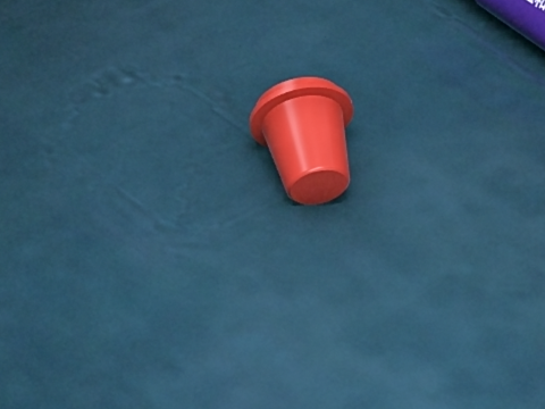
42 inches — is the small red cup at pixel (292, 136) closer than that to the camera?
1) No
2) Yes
2
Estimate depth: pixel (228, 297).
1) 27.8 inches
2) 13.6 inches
1
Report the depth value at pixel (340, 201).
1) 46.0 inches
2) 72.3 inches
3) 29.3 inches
3
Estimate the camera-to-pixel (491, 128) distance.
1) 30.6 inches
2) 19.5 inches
1
